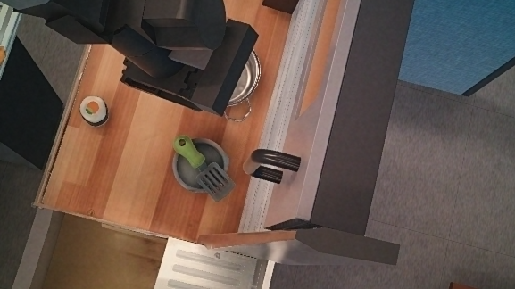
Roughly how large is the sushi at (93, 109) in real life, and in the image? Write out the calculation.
Actual size ≈ 4.0 cm
Opposite edges: (83, 99), (106, 122)
Size in pixels = √((106 − 83)² + (122 − 99)²) = 33 px
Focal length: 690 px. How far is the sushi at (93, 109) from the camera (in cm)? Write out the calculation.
Distance from the camera = focal length × actual size / size in pixels = 690 × 4.0 / 33 = 83.6 cm
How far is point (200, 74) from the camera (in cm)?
70.5
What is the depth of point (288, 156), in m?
0.435
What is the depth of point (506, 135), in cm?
153.2
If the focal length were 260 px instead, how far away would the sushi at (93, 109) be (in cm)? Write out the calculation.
Distance from the camera = focal length × actual size / size in pixels = 260 × 4.0 / 33 = 31.5 cm
